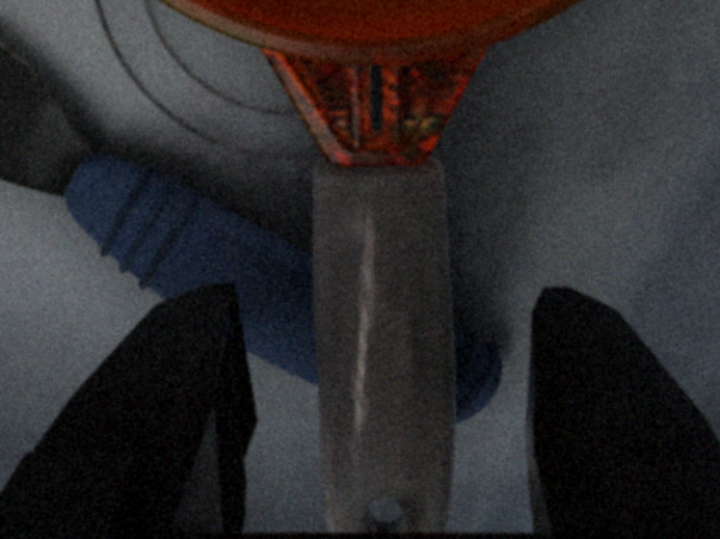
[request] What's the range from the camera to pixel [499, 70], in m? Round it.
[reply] approx. 0.15 metres
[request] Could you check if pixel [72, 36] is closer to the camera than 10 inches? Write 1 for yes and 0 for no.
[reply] 1
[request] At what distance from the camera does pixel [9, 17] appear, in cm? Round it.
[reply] approx. 15 centimetres
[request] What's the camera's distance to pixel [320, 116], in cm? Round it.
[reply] approx. 12 centimetres
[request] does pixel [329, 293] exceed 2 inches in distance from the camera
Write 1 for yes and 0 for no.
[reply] 1
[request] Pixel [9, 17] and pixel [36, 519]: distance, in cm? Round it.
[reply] approx. 10 centimetres
